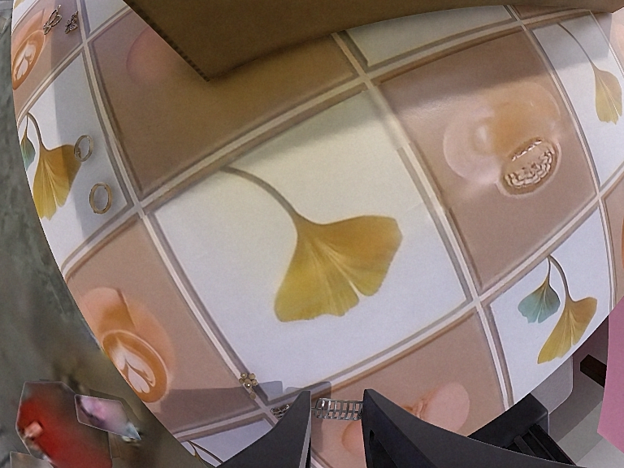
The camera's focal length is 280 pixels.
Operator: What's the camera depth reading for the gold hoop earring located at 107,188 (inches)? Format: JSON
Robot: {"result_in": 3.9}
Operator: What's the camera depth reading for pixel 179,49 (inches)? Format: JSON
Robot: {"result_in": 2.7}
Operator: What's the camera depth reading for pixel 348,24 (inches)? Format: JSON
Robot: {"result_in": 3.5}
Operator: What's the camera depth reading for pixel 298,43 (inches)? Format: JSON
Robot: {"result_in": 3.7}
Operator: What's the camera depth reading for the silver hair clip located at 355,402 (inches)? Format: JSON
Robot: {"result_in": 3.2}
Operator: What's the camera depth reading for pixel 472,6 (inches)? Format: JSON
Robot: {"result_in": 3.5}
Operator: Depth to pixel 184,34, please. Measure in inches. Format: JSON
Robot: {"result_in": 2.5}
